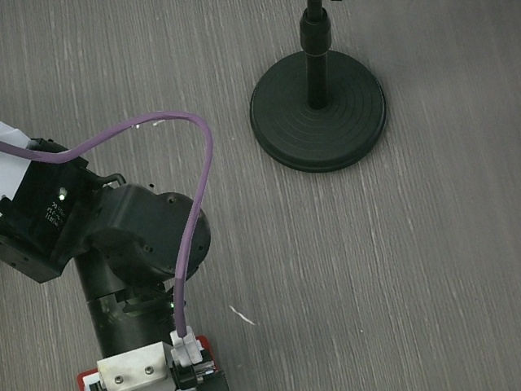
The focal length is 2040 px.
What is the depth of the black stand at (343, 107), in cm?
168.9
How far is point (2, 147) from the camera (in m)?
1.361
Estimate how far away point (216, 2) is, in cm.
172.5
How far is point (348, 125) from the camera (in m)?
1.645
